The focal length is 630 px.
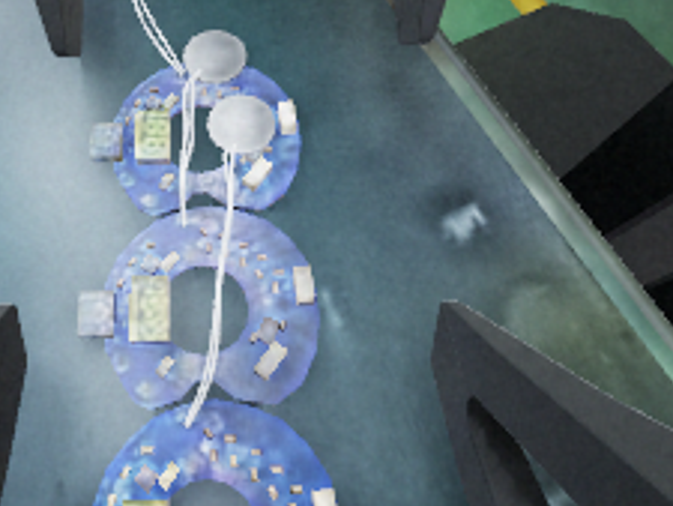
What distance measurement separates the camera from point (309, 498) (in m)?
0.137

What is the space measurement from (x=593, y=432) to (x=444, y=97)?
0.112 metres

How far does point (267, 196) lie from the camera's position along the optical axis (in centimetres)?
15.4

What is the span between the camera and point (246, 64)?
16.7 cm

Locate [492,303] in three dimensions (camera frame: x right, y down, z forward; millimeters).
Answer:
(32, 9, 157)

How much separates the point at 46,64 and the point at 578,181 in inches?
17.84

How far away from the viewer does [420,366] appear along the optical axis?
15.0cm

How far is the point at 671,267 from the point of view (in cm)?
75.3

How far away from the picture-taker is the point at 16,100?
152mm

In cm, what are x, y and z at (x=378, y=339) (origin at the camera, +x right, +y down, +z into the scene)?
(0.7, 1.8, 15.0)

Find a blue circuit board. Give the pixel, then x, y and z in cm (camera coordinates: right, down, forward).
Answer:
(115, 318), at (-5.0, 1.5, 13.9)

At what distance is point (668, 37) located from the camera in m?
1.172

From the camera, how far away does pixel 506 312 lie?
0.157 metres

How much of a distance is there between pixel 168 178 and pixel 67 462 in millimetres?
66

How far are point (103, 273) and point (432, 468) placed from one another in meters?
0.080
